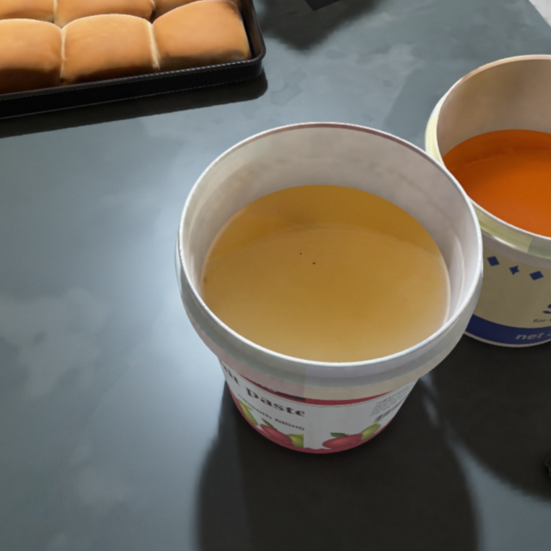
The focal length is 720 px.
Give me the depth of pixel (x=269, y=473). (Unit: millimeters) Just the number.

534

Pixel (x=349, y=529) closer than 400 mm to the lens?

No.

How far is pixel (x=269, y=473) located from pixel (x=238, y=218) in millimeters? Just the number.

190

depth of pixel (x=280, y=309)
(Unit: millimeters) Just the number.

461

Give me the range from the camera to pixel (x=238, y=218). (Unit: millimeters) Just the number.

501

Please report how much more distance separates the camera from pixel (x=500, y=277) than from pixel (x=178, y=243). (Unit: millimeters) Just the number.

82

Work out how far pixel (x=34, y=192) is from the camera's viewpoint. (Unit: millimeters) Just the number.

682

